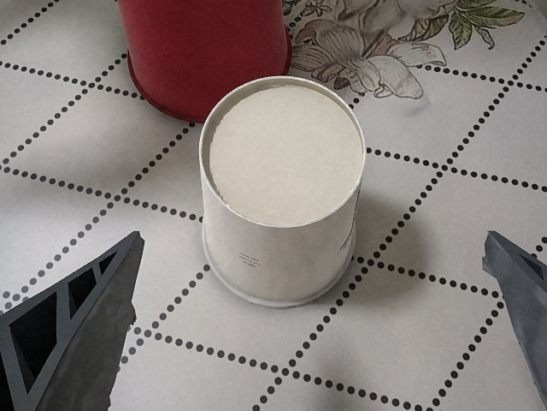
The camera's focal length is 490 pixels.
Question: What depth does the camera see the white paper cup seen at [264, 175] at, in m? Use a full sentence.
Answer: From where the picture was taken, the white paper cup seen at [264, 175] is about 0.156 m away.

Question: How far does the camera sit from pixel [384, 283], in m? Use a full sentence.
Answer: The camera sees pixel [384, 283] at a depth of 0.230 m.

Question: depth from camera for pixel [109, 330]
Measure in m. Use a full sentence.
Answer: Pixel [109, 330] sits 0.096 m from the camera.

